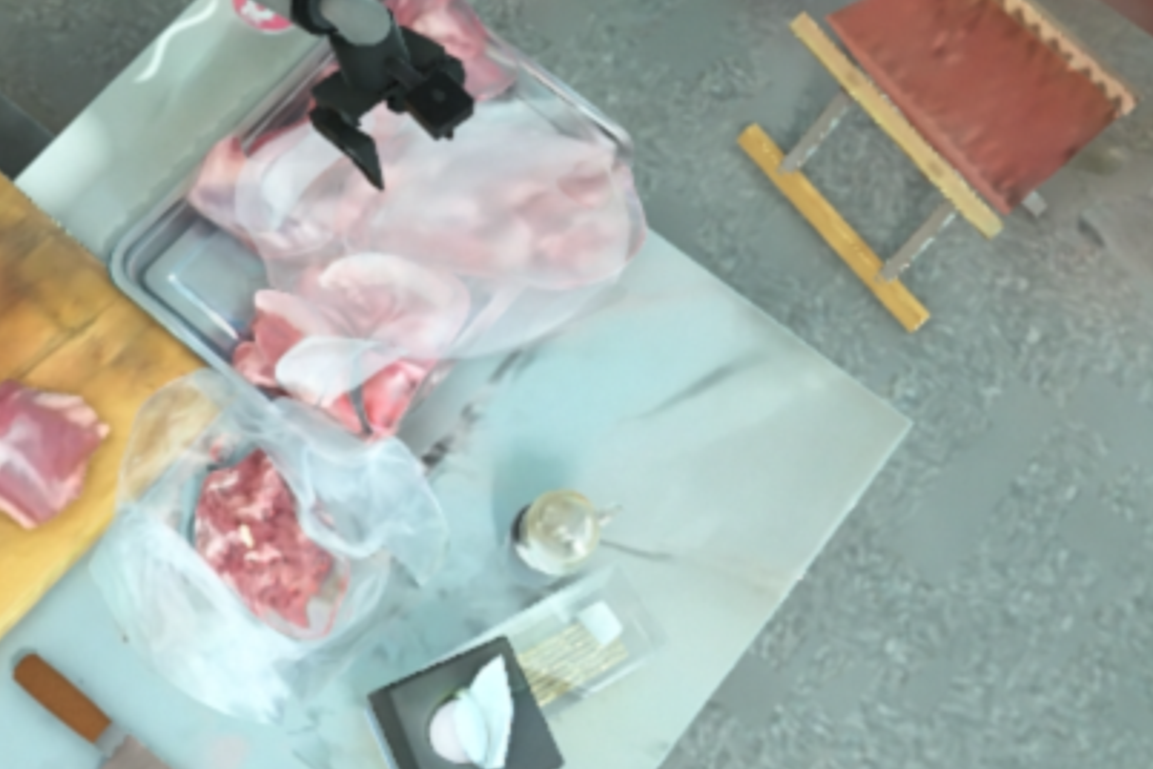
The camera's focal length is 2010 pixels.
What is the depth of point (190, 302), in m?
1.86
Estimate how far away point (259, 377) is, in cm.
179.9
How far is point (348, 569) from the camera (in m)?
1.75
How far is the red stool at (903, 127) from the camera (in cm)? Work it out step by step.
True size ≈ 36.9 cm
Edges: (808, 217), (1037, 4)
Apparent size = √((1037 − 808)² + (217 − 4)²) = 313 px
Distance from the camera = focal length × true size ÷ apparent size = 2010 × 36.9 ÷ 313 = 237.0 cm
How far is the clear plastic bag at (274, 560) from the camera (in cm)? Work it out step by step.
True size ≈ 27.5 cm
Edges: (114, 499), (407, 612)
Apparent size = √((407 − 114)² + (612 − 499)²) = 314 px
Distance from the camera = focal length × true size ÷ apparent size = 2010 × 27.5 ÷ 314 = 176.0 cm
